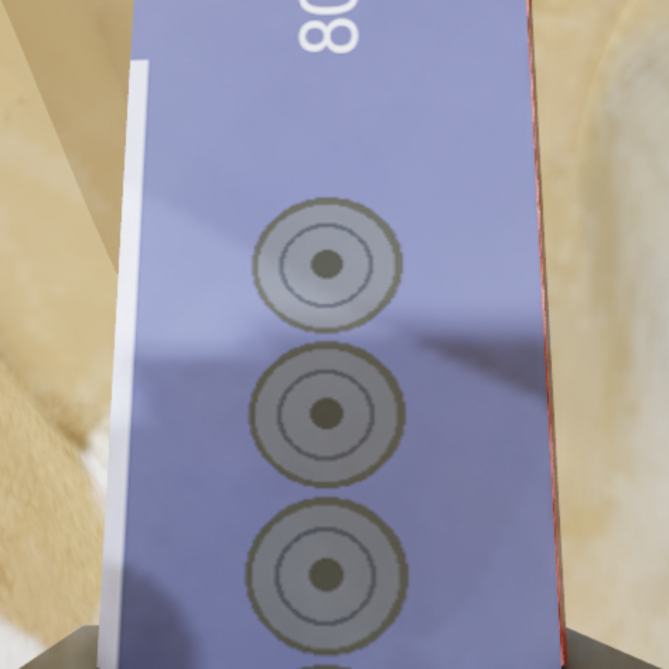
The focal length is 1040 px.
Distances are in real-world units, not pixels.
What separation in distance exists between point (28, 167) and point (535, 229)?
199 mm

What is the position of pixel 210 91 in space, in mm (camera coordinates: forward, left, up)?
(109, 13, 24)

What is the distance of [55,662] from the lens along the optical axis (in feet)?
0.29

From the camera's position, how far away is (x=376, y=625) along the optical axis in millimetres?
89

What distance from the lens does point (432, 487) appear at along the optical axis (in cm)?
9.4

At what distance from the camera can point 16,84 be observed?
26.1 centimetres

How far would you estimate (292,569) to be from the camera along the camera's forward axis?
0.09 m

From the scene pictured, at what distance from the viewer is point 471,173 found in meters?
0.11

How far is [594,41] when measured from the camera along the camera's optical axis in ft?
0.59

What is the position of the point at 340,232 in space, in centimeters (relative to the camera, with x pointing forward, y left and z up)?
(10.3, 0.0, 1.0)

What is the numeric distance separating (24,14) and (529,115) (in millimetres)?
183

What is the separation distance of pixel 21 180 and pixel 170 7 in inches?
6.81

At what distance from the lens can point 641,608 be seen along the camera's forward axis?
0.655ft

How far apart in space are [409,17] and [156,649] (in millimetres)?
68

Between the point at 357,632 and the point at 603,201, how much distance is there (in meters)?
0.10

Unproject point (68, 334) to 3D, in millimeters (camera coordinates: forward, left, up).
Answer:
(302, 78, 0)

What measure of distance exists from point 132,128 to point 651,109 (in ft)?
0.23

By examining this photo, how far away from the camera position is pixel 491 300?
10.1cm
